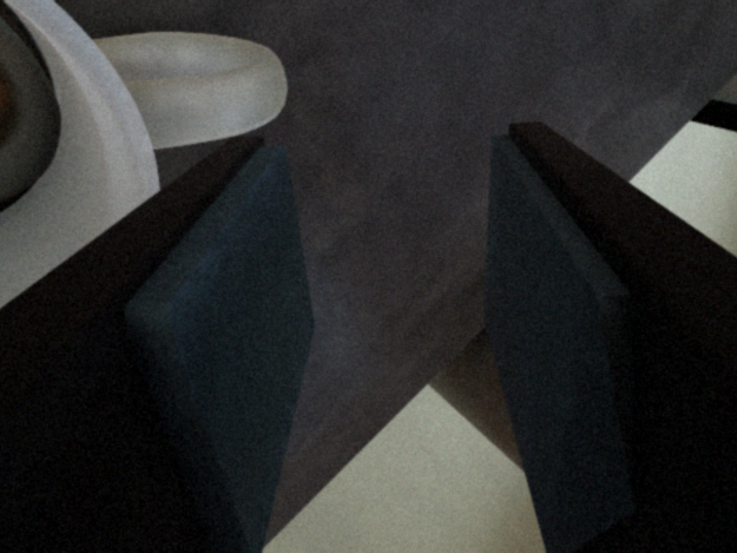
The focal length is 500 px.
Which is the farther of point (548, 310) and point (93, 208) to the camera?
point (93, 208)

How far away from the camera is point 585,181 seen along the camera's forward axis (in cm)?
4.3

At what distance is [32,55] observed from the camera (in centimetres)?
13.0

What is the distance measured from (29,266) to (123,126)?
5.5 centimetres

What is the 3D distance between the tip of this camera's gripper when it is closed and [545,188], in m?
0.029

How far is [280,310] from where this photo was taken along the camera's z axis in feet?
0.189

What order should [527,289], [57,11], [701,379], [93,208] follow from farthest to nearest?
[93,208], [57,11], [527,289], [701,379]

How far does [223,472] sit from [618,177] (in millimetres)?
41

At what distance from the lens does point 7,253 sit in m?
0.126

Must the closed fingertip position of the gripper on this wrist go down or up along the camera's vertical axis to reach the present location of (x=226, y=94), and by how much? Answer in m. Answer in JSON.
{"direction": "up", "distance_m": 0.032}

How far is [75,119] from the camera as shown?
126mm

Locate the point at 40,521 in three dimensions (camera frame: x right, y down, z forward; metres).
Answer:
(-0.015, 0.011, 0.024)

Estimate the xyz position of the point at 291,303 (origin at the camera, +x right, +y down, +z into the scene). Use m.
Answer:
(-0.009, 0.003, 0.063)

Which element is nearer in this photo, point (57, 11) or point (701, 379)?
point (701, 379)

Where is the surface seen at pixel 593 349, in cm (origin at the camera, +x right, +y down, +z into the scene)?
(1.4, 0.5, 3.1)

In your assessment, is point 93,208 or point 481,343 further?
point 481,343

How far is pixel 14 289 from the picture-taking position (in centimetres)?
11.4

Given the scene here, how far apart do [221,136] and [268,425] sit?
75 millimetres

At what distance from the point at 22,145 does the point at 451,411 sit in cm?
189.9

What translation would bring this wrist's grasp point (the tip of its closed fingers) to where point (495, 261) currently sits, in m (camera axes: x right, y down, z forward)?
(0.013, 0.003, -0.007)

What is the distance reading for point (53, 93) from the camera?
0.136m

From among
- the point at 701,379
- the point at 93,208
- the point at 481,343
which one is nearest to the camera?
the point at 701,379

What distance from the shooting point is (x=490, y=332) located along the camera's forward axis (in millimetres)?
70

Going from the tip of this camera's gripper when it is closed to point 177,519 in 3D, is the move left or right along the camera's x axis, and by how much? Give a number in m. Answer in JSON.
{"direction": "left", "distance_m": 0.017}

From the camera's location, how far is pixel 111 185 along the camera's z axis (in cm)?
10.3

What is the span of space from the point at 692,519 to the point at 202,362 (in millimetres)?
31
